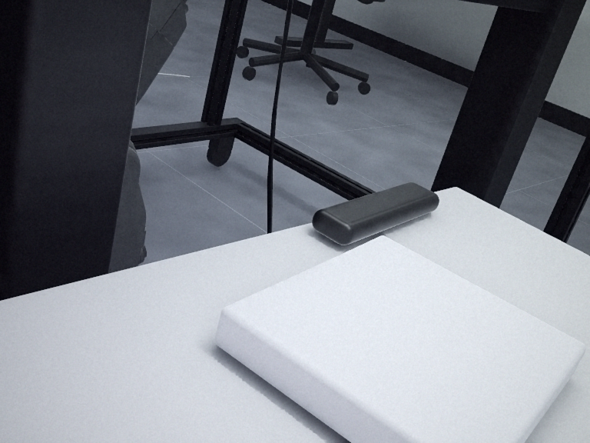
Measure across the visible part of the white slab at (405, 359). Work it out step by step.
True size ≈ 7.5 cm
Opposite edges: (270, 286), (533, 428)
Apparent size = √((533 - 270)² + (428 - 286)²) = 299 px
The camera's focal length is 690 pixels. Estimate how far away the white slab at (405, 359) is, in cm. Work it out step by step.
Distance from the camera = focal length · true size / apparent size = 690 · 7.5 / 299 = 17.3 cm
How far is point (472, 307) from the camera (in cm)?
21.0
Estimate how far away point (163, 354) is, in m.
0.174
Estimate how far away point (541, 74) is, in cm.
45.0
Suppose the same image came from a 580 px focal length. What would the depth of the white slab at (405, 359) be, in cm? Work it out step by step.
Distance from the camera = focal length · true size / apparent size = 580 · 7.5 / 299 = 14.5 cm
